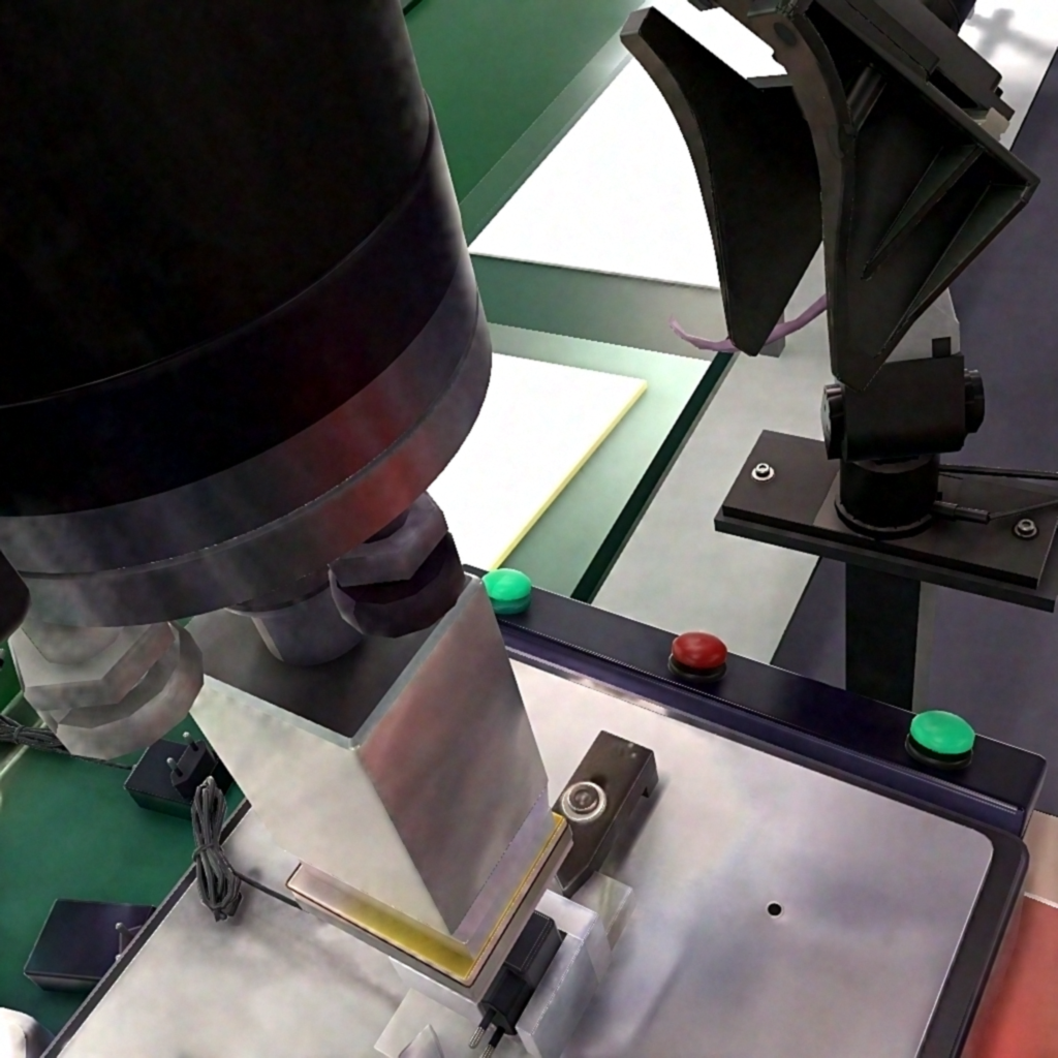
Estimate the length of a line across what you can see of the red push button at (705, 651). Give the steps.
Physical span ≈ 2.9 cm
Edges: (672, 645), (726, 655)
Span in pixels = sqrt((726 - 672)^2 + (655 - 645)^2) = 55 px
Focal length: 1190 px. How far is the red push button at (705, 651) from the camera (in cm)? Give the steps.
Distance from the camera = focal length * physical span / span in pixels = 1190 * 2.9 / 55 = 62.7 cm
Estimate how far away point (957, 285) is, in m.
2.151
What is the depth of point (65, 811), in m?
0.771
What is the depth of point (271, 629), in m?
0.325
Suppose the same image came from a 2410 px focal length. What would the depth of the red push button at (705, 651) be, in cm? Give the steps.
Distance from the camera = focal length * physical span / span in pixels = 2410 * 2.9 / 55 = 127.1 cm
